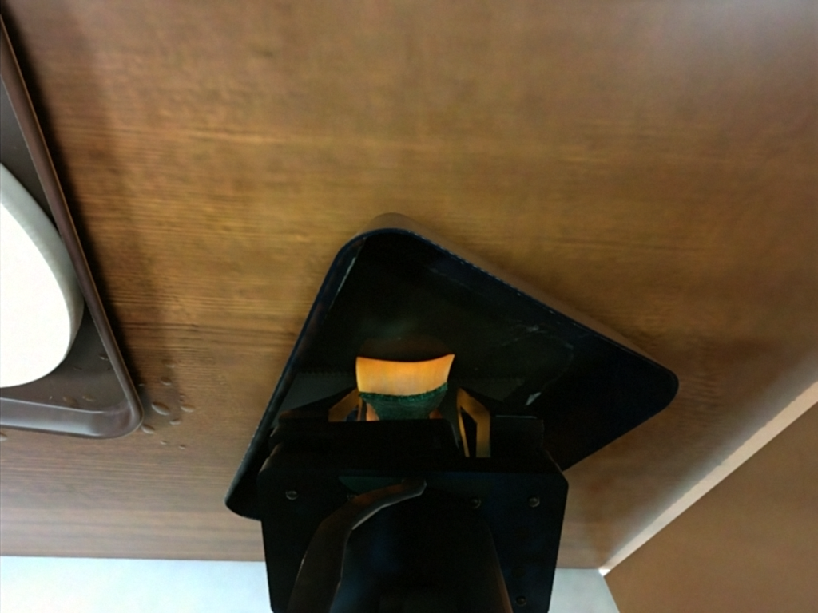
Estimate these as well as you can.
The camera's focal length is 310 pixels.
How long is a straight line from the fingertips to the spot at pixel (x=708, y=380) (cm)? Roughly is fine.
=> 21
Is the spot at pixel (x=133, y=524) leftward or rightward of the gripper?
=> left
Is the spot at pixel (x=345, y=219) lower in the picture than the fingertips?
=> no
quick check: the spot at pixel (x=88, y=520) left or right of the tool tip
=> left
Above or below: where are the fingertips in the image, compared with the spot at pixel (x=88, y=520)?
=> above
